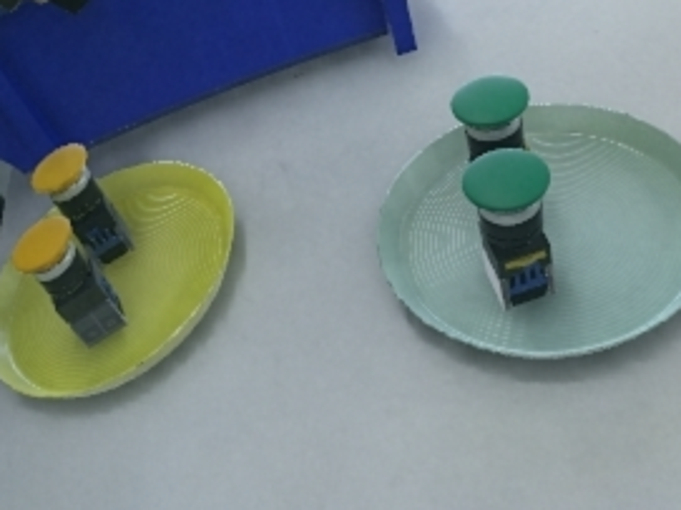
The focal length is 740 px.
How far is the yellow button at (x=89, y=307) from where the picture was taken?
424 mm
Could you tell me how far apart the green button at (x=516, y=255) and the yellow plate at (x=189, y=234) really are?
228 mm
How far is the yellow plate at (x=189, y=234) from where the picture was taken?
481 mm
